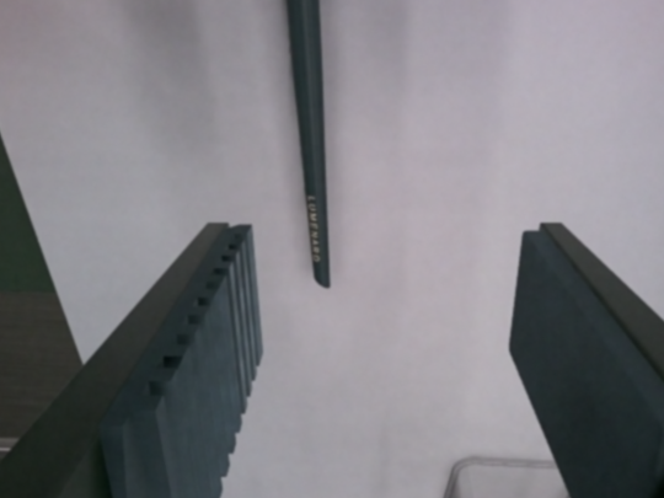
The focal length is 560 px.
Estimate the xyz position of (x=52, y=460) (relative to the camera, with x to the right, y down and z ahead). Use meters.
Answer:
(-0.021, 0.016, 0.043)

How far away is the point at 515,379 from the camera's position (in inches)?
8.33

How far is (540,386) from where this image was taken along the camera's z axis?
77 mm

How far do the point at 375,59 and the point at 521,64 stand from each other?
1.47 inches

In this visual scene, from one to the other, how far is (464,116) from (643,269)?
84mm

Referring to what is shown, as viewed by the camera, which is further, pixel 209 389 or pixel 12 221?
pixel 12 221

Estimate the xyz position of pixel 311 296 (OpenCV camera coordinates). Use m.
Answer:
(-0.007, 0.016, 0.191)

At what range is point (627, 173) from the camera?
6.13 inches

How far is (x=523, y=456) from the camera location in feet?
0.795

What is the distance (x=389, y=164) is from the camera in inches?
6.24

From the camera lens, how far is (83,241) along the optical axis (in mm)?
181

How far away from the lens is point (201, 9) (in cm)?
13.6

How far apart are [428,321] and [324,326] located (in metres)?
0.037

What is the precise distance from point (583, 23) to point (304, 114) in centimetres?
7.2

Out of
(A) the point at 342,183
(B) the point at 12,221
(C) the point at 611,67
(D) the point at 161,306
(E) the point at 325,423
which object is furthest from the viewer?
(B) the point at 12,221

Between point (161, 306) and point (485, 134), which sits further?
point (485, 134)

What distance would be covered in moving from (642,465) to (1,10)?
0.160m

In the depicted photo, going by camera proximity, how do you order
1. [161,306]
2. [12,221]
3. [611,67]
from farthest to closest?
1. [12,221]
2. [611,67]
3. [161,306]

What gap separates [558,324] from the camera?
0.069 m

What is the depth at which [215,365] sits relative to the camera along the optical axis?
67mm

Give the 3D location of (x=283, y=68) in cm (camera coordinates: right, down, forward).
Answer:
(-1.2, -4.7, 14.4)

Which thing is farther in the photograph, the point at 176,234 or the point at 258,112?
the point at 176,234
